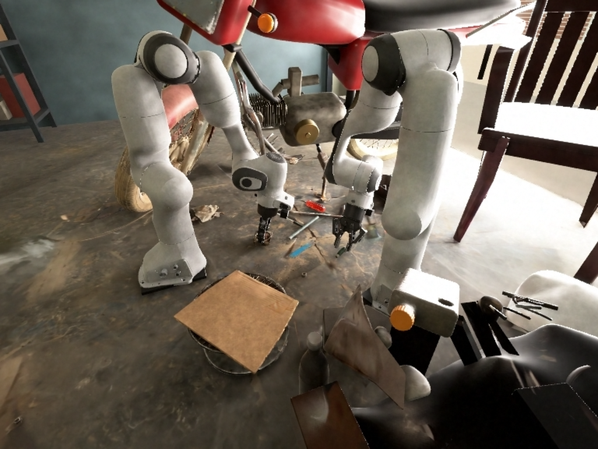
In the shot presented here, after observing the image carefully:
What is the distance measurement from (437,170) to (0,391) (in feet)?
3.77

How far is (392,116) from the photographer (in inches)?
31.71

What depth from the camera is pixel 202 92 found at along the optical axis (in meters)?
0.80

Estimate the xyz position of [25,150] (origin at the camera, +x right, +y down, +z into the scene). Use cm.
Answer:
(-182.8, -49.2, 205.4)

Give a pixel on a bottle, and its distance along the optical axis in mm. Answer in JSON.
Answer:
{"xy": [316, 369], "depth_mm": 584}

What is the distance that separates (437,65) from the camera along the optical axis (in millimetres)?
643

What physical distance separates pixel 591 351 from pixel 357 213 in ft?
2.18

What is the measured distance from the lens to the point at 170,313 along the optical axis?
92.5 cm

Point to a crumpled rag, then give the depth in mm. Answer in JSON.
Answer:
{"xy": [200, 213], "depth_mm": 1343}

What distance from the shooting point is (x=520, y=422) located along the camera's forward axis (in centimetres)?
51.7

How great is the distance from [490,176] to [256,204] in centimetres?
93.4

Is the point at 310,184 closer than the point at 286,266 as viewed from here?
No

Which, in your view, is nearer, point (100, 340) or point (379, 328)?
point (379, 328)

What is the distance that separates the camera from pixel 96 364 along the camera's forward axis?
2.606 feet

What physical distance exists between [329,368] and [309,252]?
453 millimetres

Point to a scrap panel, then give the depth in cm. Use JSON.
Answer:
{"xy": [342, 344], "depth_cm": 58.8}

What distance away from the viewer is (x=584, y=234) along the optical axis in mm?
1220

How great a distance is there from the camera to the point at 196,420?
682 millimetres

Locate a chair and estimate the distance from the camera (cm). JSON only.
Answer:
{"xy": [513, 132], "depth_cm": 92.4}

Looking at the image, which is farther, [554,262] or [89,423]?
[554,262]

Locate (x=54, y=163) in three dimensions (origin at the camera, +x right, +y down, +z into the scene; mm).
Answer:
(-1488, -373, 1875)
